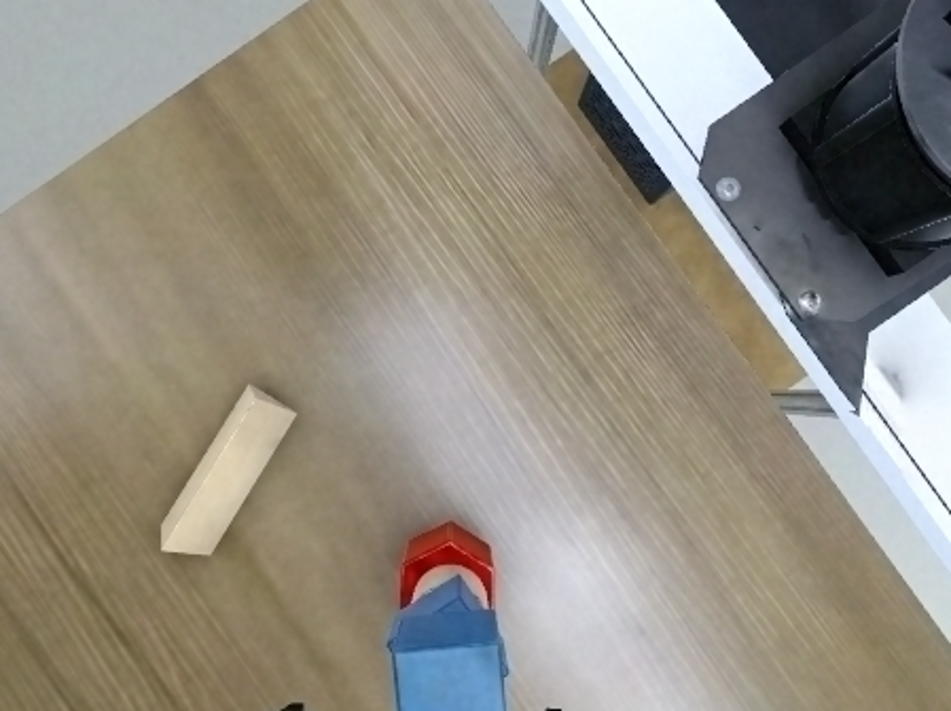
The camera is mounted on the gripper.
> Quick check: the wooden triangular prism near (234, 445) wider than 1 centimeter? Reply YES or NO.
YES.
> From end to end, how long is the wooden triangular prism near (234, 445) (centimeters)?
About 7.7 centimeters.
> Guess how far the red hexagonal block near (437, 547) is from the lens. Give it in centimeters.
About 27.7 centimeters.
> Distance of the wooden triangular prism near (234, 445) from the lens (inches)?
About 11.8 inches.
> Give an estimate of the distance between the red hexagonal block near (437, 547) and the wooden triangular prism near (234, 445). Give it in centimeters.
About 9.7 centimeters.
